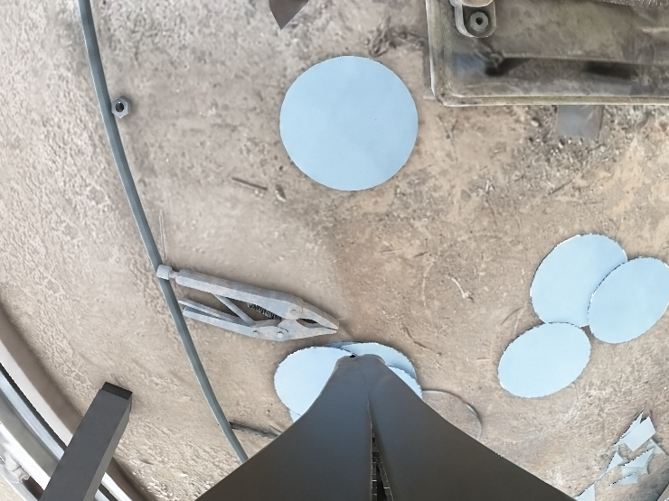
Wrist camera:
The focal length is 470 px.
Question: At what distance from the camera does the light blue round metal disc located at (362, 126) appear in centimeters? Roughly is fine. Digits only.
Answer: 38

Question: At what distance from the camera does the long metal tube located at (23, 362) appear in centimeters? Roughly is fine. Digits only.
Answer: 51

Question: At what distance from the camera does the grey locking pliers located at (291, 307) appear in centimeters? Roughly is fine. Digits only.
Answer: 46

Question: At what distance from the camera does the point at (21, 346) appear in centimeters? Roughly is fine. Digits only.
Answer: 51

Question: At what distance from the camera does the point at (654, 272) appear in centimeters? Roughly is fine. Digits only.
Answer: 43

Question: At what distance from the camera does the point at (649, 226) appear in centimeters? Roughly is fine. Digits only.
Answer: 41

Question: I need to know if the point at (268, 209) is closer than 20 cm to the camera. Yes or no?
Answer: No.

